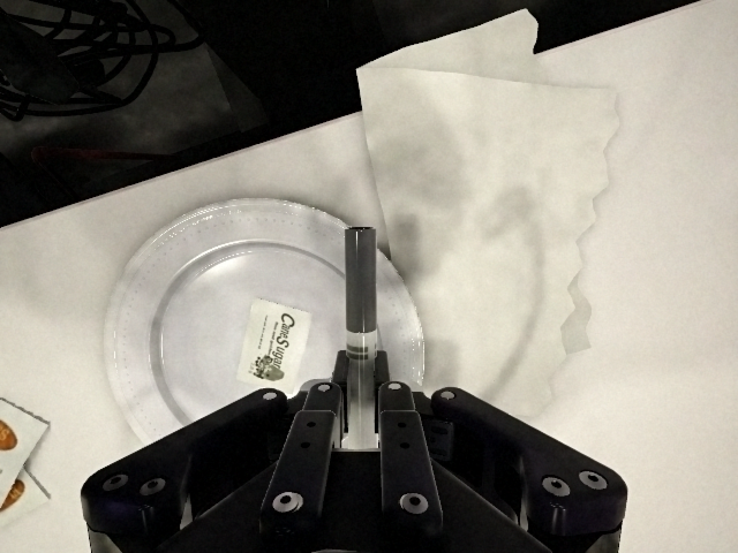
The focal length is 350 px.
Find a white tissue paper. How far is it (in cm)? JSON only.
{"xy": [473, 161], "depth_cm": 19.8}
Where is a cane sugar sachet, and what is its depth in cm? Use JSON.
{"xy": [277, 323], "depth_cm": 21.2}
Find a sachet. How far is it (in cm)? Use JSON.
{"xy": [29, 499], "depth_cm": 23.5}
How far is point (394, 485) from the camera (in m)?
0.076
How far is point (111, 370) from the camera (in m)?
0.209
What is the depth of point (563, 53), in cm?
19.2
